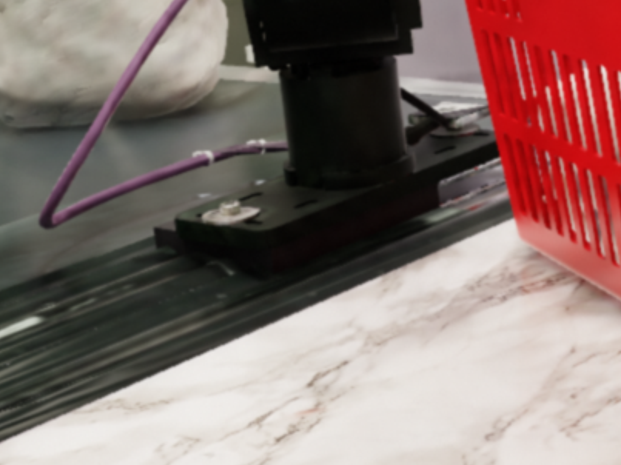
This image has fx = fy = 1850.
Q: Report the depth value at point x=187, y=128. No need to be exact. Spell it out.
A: One hundred twenty-five centimetres
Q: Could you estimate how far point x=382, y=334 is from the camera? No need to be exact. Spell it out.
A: Seventy-nine centimetres
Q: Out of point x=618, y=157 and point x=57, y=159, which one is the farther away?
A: Point x=57, y=159
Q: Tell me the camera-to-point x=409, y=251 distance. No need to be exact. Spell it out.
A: Ninety-one centimetres
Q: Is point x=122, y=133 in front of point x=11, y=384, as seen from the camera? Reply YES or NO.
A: NO
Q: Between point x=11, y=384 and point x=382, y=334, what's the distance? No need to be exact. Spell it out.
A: Sixteen centimetres
